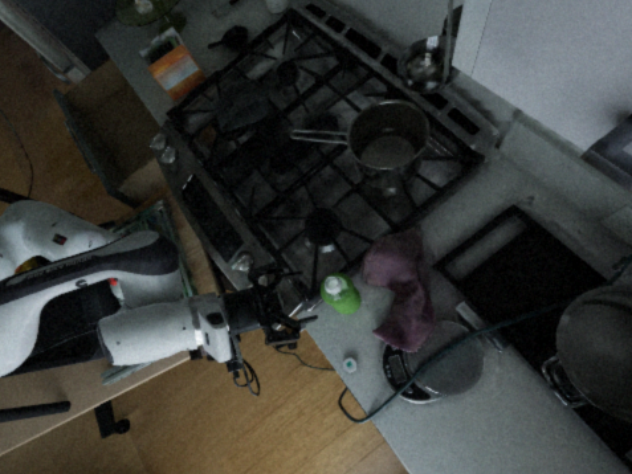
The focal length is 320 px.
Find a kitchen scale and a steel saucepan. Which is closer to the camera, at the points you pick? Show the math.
Kitchen scale: pixel (440, 372), depth ≈ 62.5 cm
Steel saucepan: pixel (375, 139), depth ≈ 78.5 cm
Comparison: 62.5 < 78.5
Closer: kitchen scale
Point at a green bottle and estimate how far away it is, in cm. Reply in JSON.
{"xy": [345, 301], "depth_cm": 59.0}
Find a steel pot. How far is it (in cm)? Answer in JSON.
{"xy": [599, 347], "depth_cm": 58.5}
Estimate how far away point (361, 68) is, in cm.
91.1
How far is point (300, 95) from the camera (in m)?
0.89
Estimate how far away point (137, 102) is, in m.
1.39
